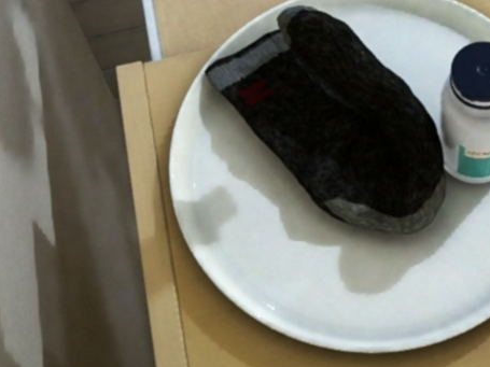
(1) I'd like to know the width of the black sock. I need it in mm.
Solution: Around 94 mm across.
(2) Checking: how far is the black sock from my camera right now? I need it in mm.
Solution: The depth is 738 mm.
